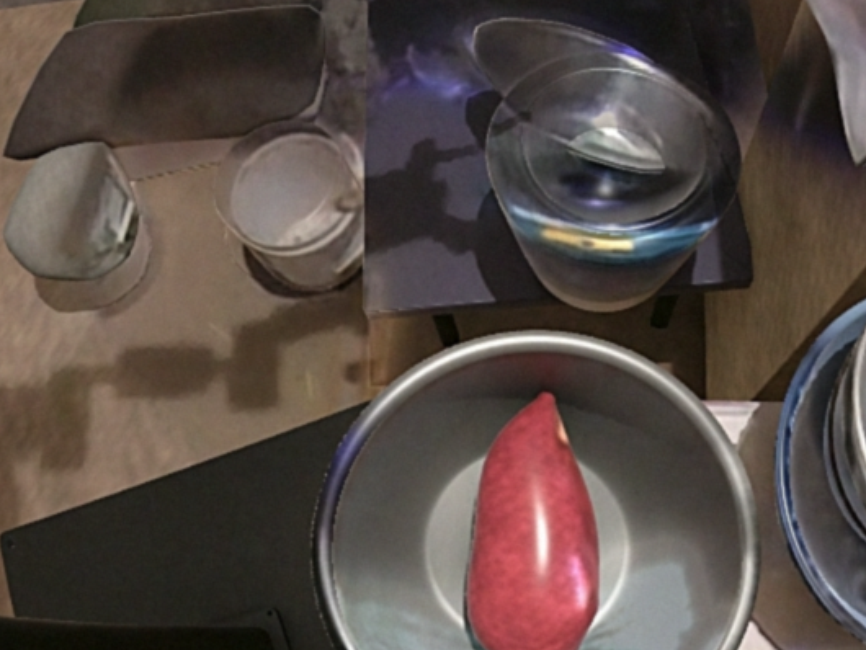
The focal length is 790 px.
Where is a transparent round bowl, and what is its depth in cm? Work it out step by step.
Location: (611, 218)
Opposite edges: (599, 34), (632, 306)
Span in pixels = sqrt((632 - 599)^2 + (306 - 34)^2) = 274 px
Real span ≈ 33.0 cm
Depth = focal length * real span / span in pixels = 790 * 33.0 / 274 = 95.1 cm
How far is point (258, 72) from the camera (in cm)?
130.8
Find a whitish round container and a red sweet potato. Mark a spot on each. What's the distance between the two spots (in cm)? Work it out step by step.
Whitish round container: at (304, 240), depth ≈ 119.9 cm
Red sweet potato: at (510, 593), depth ≈ 23.4 cm
Gap across the image ≈ 35.4 cm
Depth gap = 119.9 - 23.4 = 96.5 cm
Total distance = sqrt(gap across the image^2 + depth gap^2) = sqrt(35.4^2 + 96.5^2) = 102.8 cm
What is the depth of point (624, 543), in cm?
28.2
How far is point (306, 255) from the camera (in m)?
1.234
